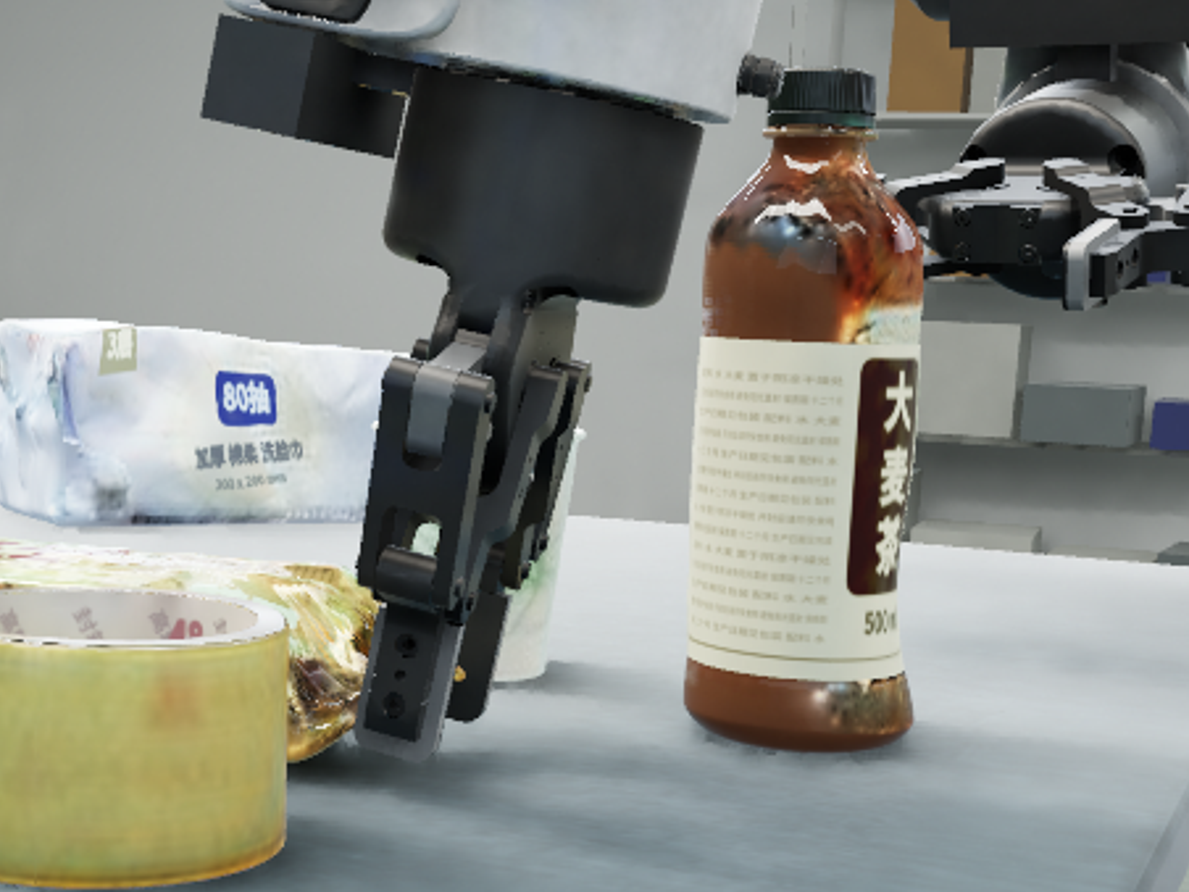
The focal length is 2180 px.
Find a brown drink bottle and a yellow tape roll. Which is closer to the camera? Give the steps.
Brown drink bottle: pixel (777, 309), depth ≈ 60.9 cm
Yellow tape roll: pixel (35, 727), depth ≈ 45.9 cm
Compare the depths: 45.9 < 60.9
Closer: yellow tape roll
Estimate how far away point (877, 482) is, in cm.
61.8
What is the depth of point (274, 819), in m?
0.495
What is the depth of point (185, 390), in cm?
113.4
